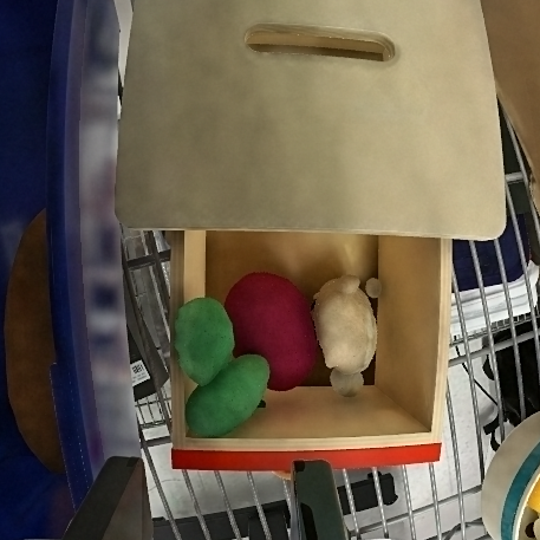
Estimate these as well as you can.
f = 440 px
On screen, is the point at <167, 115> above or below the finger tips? In the 2D image, the point at <167, 115> is above the finger tips.
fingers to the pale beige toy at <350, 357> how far The gap between the jaw tips and the pale beige toy at <350, 357> is about 137 mm.
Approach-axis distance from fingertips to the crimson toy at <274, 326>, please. The approach-axis offset between the TCP and the crimson toy at <274, 326> is 119 mm.
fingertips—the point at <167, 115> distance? The point at <167, 115> sits 129 mm from the gripper's fingertips.
